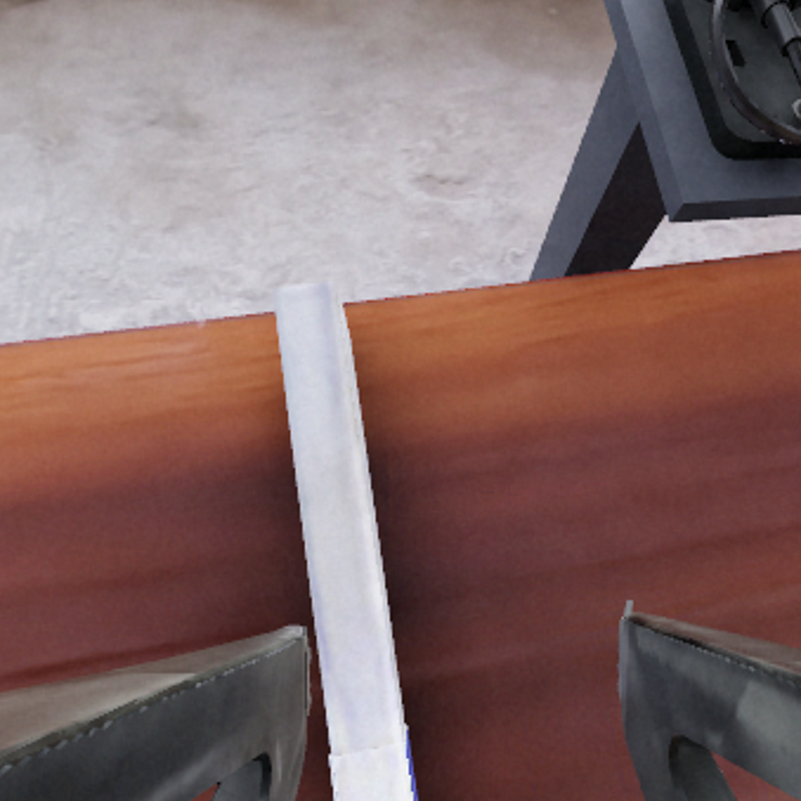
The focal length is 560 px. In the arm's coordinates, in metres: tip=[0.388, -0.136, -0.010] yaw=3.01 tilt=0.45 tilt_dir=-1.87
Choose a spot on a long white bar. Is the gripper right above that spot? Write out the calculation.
Long white bar: at (362, 724)
Spot straight below the gripper: (437, 632)
Gap right in the picture ≈ -0.018 m
Gap up in the picture ≈ -0.017 m
Picture right, in the arm's axes = (cos(yaw), sin(yaw)) = (cos(3.01), sin(3.01)) = (-0.991, 0.131)
Picture up, in the arm's axes = (-sin(yaw), cos(yaw)) = (-0.131, -0.991)
Move = gap right * picture right + gap up * picture up = -0.018 * (-0.991, 0.131) + (-0.017) * (-0.131, -0.991) = (0.020, 0.014) m
New position = tip + move = (0.388, -0.136) + (0.020, 0.014) = (0.408, -0.122) m
Distance to move = sqrt(0.020^2 + 0.014^2) = 0.024 m
Lined up (within 0.02 m)? 0.024 >= 0.02, so no
